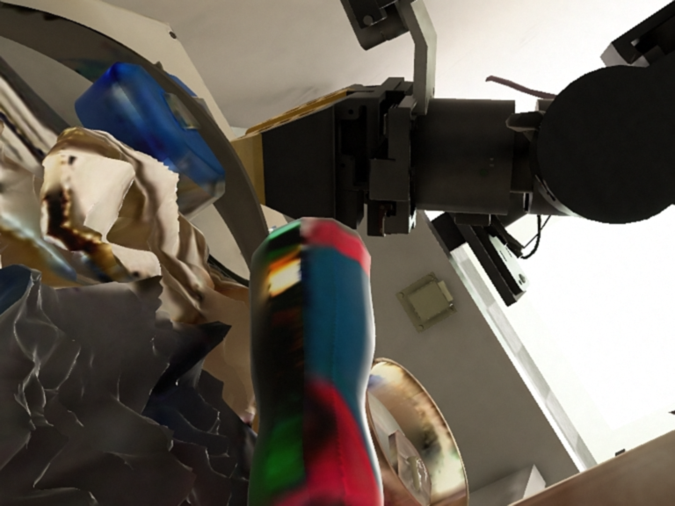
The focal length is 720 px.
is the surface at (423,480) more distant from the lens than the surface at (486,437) no
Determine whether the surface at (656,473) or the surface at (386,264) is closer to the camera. the surface at (656,473)
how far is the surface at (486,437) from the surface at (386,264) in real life 18.8 centimetres
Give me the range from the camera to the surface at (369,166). 33.9 centimetres
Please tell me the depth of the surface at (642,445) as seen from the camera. 35.7 centimetres
